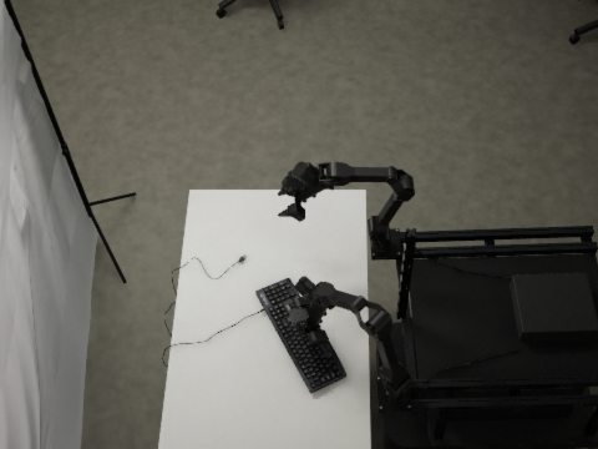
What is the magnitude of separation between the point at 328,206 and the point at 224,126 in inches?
55.68

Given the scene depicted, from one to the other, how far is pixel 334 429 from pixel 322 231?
0.789 metres

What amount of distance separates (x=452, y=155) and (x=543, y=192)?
0.485 meters

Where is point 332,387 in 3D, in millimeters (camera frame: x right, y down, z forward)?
(112, 550, 2995)

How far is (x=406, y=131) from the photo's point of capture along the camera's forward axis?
4.605 metres

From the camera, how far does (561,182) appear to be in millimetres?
4385

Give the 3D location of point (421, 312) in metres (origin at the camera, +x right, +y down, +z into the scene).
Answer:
(0.437, 0.313, 3.162)

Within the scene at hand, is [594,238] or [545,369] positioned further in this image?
[594,238]

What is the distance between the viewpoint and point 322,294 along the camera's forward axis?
2838 mm

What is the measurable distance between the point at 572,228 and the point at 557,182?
3.673 ft

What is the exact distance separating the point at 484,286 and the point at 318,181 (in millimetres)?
777

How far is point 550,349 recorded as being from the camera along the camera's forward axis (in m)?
3.063

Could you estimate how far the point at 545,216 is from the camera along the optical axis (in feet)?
14.021

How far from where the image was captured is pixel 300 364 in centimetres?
302.0

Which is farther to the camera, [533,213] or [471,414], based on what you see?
[533,213]

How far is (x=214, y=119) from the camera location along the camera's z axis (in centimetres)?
470.0

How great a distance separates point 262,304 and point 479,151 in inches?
71.89

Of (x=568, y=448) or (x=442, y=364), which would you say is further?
(x=568, y=448)

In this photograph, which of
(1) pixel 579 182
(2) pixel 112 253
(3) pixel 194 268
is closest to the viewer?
(3) pixel 194 268

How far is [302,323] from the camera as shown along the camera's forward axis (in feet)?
9.602

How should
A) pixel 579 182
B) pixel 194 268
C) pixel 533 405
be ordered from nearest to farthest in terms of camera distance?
pixel 533 405
pixel 194 268
pixel 579 182

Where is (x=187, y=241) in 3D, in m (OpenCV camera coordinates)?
(-0.424, 0.064, 3.354)

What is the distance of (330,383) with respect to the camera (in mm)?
2990
